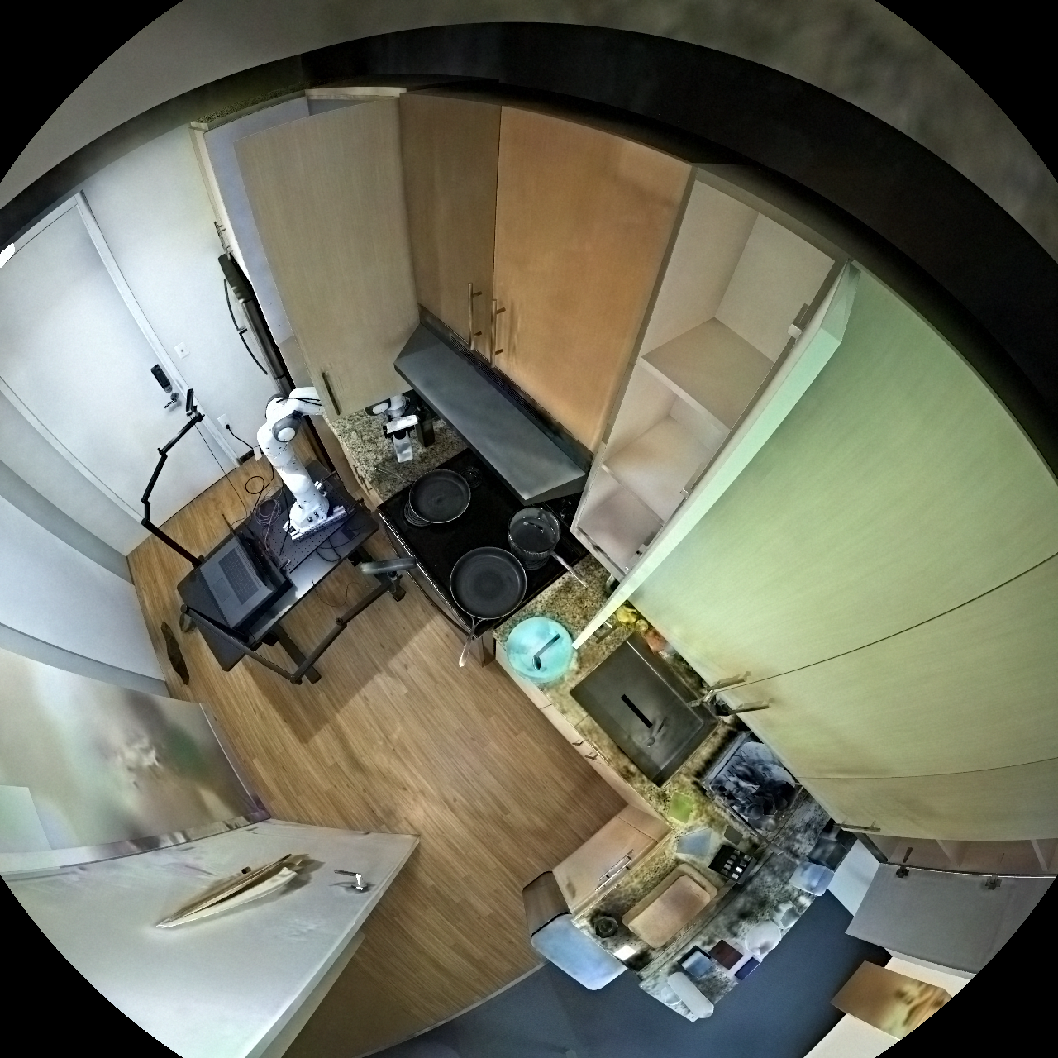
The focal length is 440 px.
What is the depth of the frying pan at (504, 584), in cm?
176.7
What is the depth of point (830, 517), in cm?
53.8
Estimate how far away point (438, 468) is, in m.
2.025
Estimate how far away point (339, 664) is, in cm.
249.1
